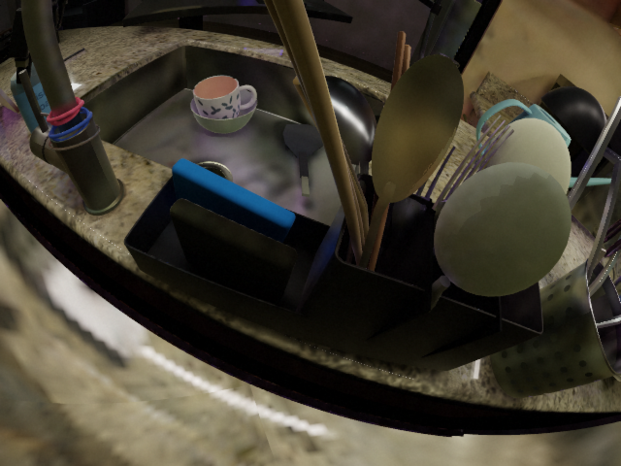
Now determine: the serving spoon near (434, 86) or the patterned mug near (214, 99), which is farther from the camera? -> the patterned mug
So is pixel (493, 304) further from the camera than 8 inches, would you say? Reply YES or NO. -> NO
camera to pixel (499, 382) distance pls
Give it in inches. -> 8.3 inches
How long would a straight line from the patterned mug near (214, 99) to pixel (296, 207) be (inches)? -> 10.7 inches
